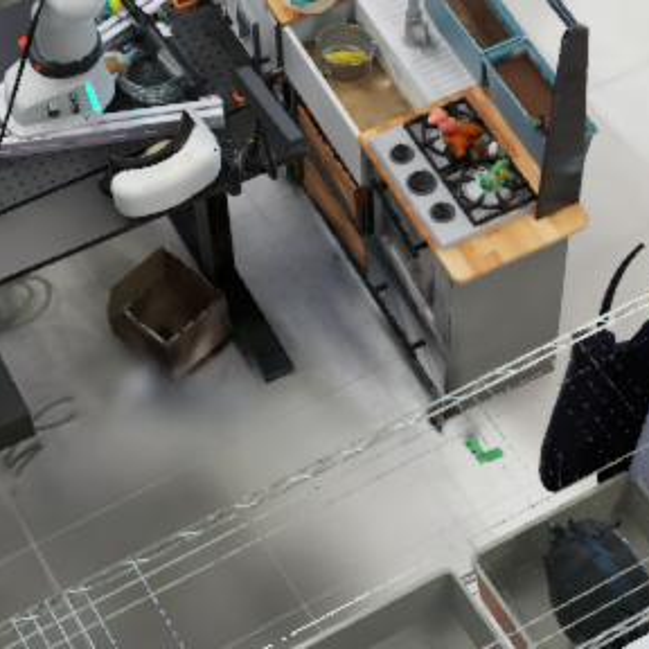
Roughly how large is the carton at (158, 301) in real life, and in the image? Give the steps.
Actual size ≈ 23.7 cm
Edges: (131, 270), (205, 354)
Size in the image = √((205 − 131)² + (354 − 270)²) = 112 px
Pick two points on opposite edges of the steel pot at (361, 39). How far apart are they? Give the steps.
Actual size ≈ 11.9 cm
Edges: (316, 51), (374, 51)
Size in the image = 374 − 316 = 58 px
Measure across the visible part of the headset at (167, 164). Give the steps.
Actual size ≈ 21.4 cm
Edges: (115, 198), (213, 135)
Size in the image = √((213 − 115)² + (198 − 135)²) = 117 px
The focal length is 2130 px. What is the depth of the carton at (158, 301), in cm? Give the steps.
Distance from the camera = focal length × actual size / size in the image = 2130 × 23.7 / 112 = 450.7 cm
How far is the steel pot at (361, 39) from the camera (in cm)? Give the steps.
Distance from the camera = focal length × actual size / size in the image = 2130 × 11.9 / 58 = 437.0 cm
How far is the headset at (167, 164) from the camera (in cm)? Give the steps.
Distance from the camera = focal length × actual size / size in the image = 2130 × 21.4 / 117 = 389.6 cm
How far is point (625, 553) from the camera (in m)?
3.270
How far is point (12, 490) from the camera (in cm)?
438.2
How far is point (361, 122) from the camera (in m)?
4.257
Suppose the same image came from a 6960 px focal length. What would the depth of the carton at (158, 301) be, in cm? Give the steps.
Distance from the camera = focal length × actual size / size in the image = 6960 × 23.7 / 112 = 1472.8 cm
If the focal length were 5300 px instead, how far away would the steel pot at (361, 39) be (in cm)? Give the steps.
Distance from the camera = focal length × actual size / size in the image = 5300 × 11.9 / 58 = 1087.4 cm
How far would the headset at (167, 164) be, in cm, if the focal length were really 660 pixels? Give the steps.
Distance from the camera = focal length × actual size / size in the image = 660 × 21.4 / 117 = 120.7 cm
